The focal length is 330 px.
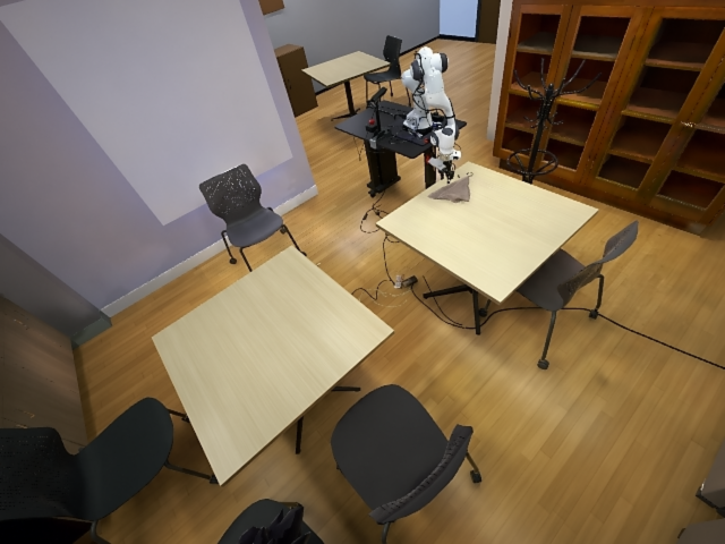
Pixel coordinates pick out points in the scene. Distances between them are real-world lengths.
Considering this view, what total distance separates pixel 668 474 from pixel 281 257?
7.471 ft

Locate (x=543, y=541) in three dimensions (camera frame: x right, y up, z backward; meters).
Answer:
(0.824, -1.227, -1.492)

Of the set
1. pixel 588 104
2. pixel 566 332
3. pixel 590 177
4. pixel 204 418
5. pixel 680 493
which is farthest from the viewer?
pixel 590 177

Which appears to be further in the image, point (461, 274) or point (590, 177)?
point (590, 177)

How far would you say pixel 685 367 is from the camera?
6.154 feet

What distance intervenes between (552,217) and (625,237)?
39.8cm

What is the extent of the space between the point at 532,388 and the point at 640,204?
1881mm

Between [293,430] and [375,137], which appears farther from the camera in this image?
[375,137]

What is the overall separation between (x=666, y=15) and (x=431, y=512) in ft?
10.122

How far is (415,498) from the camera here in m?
0.991

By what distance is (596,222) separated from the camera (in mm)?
2725

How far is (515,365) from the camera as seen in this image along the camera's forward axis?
2.045 meters

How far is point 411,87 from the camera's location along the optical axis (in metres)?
2.222

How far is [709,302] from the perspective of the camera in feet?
6.925

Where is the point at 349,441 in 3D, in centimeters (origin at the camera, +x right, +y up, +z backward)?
(-5.9, -77.2, -149.1)

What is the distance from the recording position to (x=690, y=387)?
1807 mm

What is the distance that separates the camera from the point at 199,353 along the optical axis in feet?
5.321
